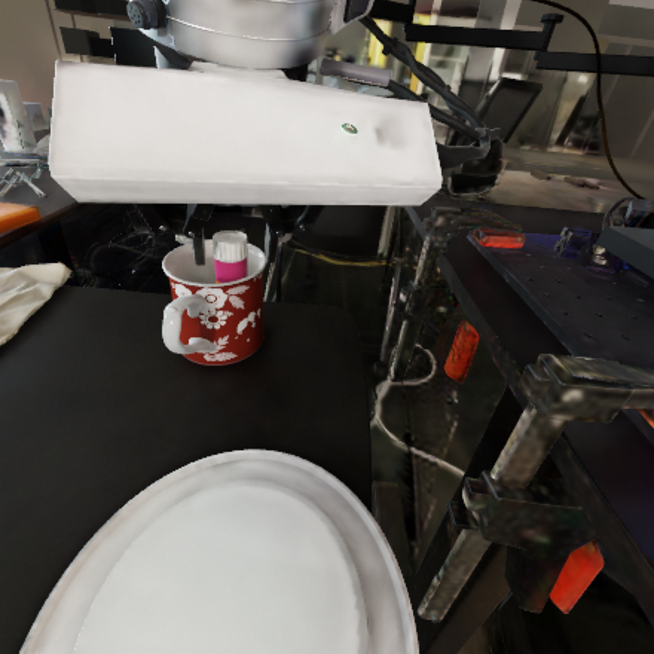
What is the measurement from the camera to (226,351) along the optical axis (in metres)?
0.338

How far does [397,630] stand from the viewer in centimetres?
21.0

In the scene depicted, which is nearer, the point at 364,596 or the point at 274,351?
the point at 364,596

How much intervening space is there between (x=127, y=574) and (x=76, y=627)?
0.027 m

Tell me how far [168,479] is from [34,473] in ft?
0.307

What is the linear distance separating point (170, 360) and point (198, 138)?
0.281 meters

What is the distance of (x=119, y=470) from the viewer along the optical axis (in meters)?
0.262

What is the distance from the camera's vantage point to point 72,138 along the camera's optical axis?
0.315 feet

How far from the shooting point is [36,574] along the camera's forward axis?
215mm

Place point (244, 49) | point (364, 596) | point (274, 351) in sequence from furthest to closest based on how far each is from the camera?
point (274, 351) > point (364, 596) > point (244, 49)

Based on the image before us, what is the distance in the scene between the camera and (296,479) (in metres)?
0.266

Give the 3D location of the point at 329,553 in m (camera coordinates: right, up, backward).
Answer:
(0.001, -0.127, -0.224)

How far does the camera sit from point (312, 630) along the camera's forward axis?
19.8cm

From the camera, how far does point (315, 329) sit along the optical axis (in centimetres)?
40.7

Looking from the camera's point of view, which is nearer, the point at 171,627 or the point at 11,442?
the point at 171,627

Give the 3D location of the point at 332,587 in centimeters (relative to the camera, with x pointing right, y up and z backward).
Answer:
(0.2, -13.7, -21.2)

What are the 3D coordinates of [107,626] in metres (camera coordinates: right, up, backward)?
(-0.107, -0.141, -0.191)

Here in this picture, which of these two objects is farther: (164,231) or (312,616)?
(164,231)

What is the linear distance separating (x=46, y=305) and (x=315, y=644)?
416 mm

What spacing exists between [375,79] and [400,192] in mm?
91

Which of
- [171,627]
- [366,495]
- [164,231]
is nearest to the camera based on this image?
[171,627]

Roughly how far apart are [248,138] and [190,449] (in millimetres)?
242

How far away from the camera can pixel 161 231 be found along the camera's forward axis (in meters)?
0.240
